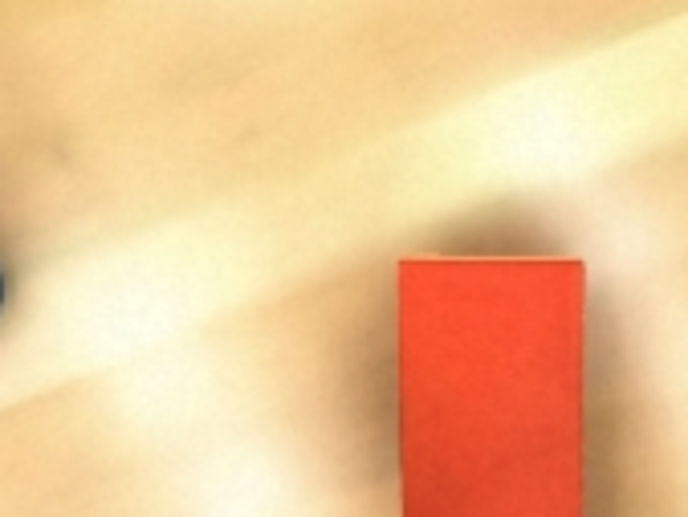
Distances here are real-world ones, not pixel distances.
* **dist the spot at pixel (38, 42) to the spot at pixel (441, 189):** 10.0 cm.
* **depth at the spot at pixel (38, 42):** 21.2 cm.
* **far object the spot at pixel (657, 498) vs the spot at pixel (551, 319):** The spot at pixel (657, 498).
